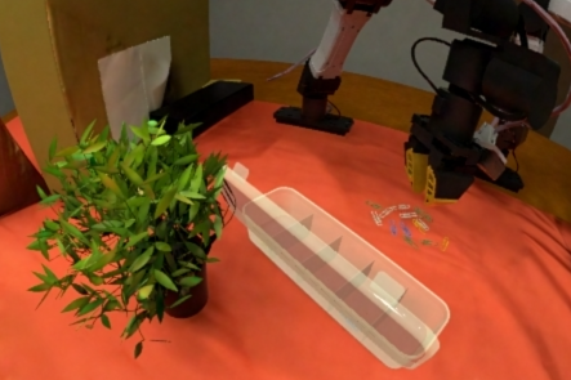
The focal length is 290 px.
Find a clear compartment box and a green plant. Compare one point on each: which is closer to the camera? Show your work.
Clear compartment box: at (325, 247), depth ≈ 22.2 cm
Green plant: at (156, 266), depth ≈ 18.4 cm
Compare the depths: 18.4 < 22.2
Closer to the camera: green plant
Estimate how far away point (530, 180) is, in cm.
60.7
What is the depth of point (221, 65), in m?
1.23
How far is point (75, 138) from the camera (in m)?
0.39
